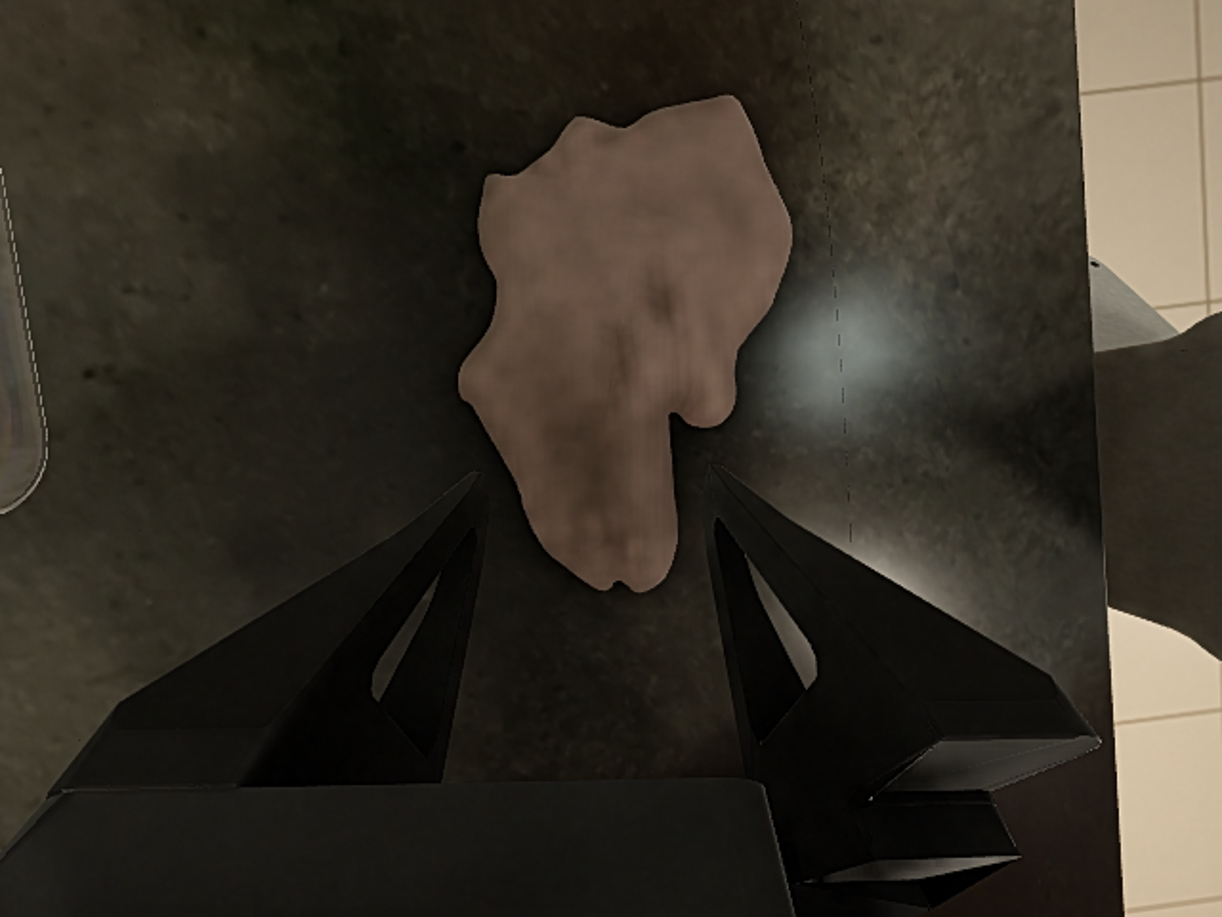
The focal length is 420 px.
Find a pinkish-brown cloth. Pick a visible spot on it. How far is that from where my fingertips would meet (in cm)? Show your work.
Where the fingertips would meet: pixel (595, 485), depth ≈ 11.9 cm
Pinkish-brown cloth: pixel (665, 295), depth ≈ 17.4 cm
Forward = object depth − fingertip depth = 17.4 − 11.9 = 5.5 cm
Right of the fingertips ≈ 2.7 cm
Down from the fingertips ≈ -7.5 cm
Straight-line distance = √(forward² + right² + down²) = √(5.5² + 2.7² + (-7.5)²) = 9.7 cm
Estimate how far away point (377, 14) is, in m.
0.187
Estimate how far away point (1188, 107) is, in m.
0.919
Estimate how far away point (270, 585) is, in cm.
20.0
